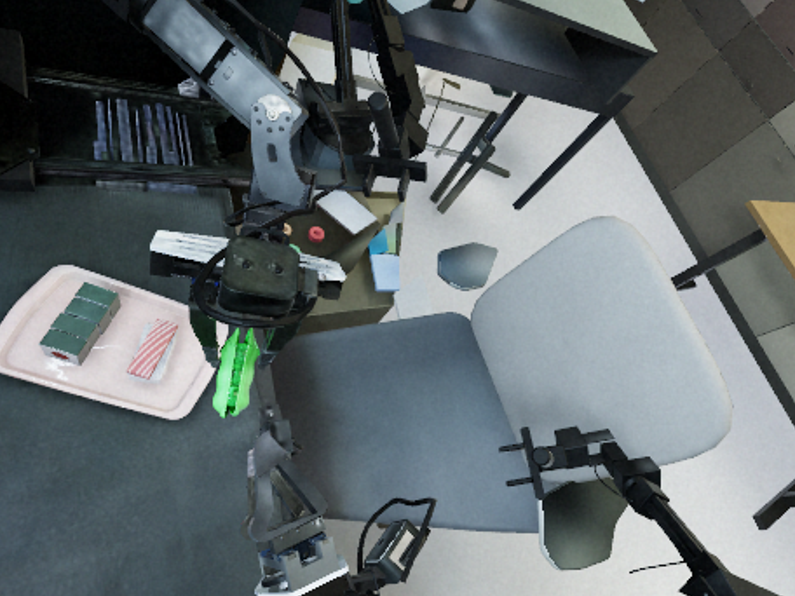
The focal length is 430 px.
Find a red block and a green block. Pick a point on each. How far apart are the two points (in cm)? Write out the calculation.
Red block: pixel (152, 342), depth: about 53.6 cm
Green block: pixel (70, 345), depth: about 49.3 cm
Gap across the image: about 6.6 cm
Depth gap = 53.6 - 49.3 = 4.3 cm
Distance = sqrt(gap across the image^2 + depth gap^2) = sqrt(6.6^2 + 4.3^2) = 7.9 cm
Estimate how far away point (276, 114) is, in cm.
31.1
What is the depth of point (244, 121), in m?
0.315
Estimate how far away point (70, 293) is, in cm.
54.9
